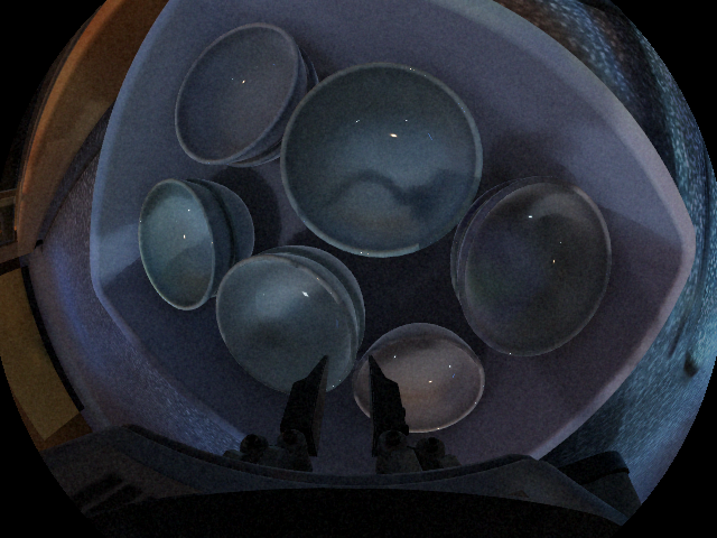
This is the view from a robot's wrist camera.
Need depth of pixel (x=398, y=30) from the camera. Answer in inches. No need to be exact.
Roughly 4 inches

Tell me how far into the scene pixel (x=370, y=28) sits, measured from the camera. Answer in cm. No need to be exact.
Roughly 10 centimeters

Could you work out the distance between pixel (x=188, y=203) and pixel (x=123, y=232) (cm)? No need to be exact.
Roughly 7 centimeters

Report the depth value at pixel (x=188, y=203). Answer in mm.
Roughly 201 millimeters

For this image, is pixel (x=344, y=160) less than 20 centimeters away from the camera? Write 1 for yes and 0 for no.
1

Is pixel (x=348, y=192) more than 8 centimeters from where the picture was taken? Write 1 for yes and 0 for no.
1

